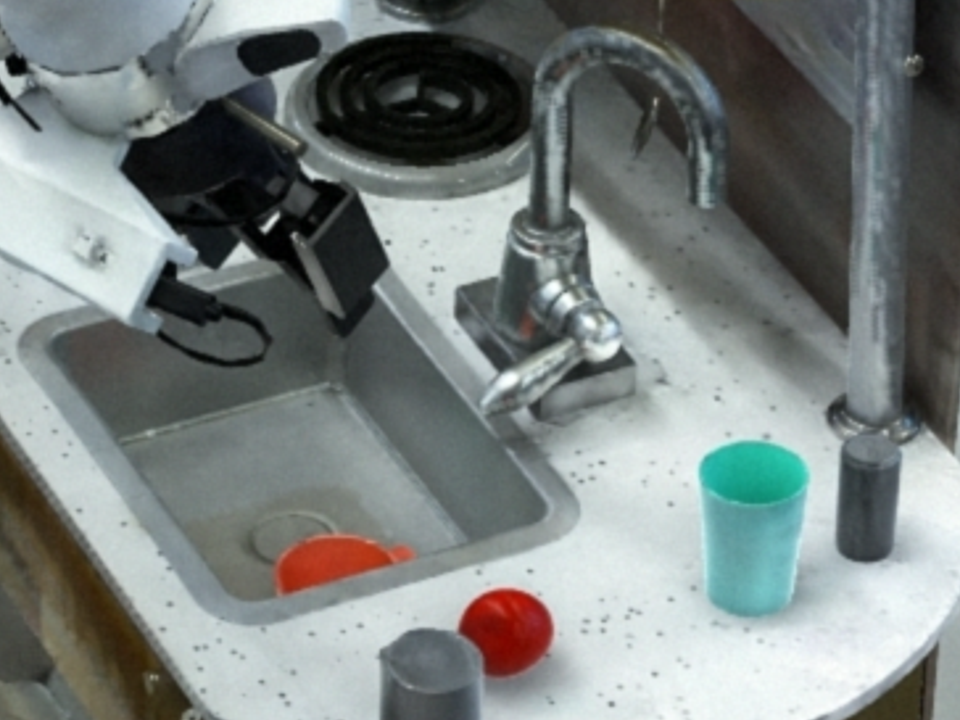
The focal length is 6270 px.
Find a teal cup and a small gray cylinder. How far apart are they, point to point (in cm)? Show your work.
Teal cup: pixel (747, 491), depth ~ 276.1 cm
Small gray cylinder: pixel (869, 541), depth ~ 278.0 cm
Gap across the image ~ 5.9 cm
Depth gap = 278.0 - 276.1 = 1.9 cm
Distance = sqrt(gap across the image**2 + depth gap**2) = sqrt(5.9**2 + 1.9**2) = 6.2 cm
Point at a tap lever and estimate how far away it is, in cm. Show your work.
Position in the image: (510, 394)
Edges: (488, 384), (610, 311)
Apparent size = sqrt((610 - 488)**2 + (384 - 311)**2) = 142 px
Real size ~ 6.5 cm
Distance = focal length * real size / apparent size = 6270 * 6.5 / 142 = 287.0 cm
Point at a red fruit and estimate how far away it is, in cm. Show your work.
Position in the image: (520, 634)
Edges: (486, 593), (529, 666)
Apparent size = sqrt((529 - 486)**2 + (666 - 593)**2) = 85 px
Real size ~ 3.7 cm
Distance = focal length * real size / apparent size = 6270 * 3.7 / 85 = 272.9 cm
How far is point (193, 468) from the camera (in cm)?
294.6
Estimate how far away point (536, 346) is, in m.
2.880
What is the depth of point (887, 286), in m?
2.810
